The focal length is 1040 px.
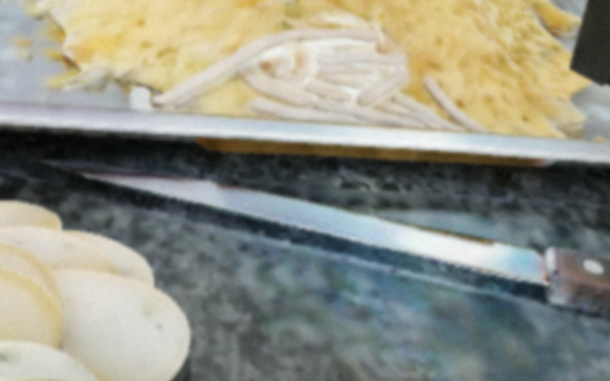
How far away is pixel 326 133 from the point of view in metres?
0.371

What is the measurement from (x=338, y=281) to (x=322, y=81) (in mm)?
91

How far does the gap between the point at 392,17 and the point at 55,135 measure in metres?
0.145

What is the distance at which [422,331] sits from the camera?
1.102ft

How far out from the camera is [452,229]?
0.384m

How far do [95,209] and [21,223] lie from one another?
3.2cm

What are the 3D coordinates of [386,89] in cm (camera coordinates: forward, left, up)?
(40.8, -3.1, 3.9)

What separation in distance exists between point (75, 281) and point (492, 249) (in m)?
0.147

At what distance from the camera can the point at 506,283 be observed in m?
0.365

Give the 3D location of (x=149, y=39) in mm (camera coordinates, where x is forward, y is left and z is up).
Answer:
(416, 63, 61)

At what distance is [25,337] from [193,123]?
109mm

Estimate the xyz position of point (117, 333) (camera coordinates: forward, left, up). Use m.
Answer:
(0.292, 0.054, -0.041)

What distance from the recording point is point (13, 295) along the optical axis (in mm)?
286

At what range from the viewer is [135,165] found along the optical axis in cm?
37.2

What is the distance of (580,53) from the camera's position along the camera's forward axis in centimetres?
17.6

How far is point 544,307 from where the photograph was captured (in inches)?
14.16

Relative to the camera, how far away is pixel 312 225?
0.355 metres

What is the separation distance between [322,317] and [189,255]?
4.8cm
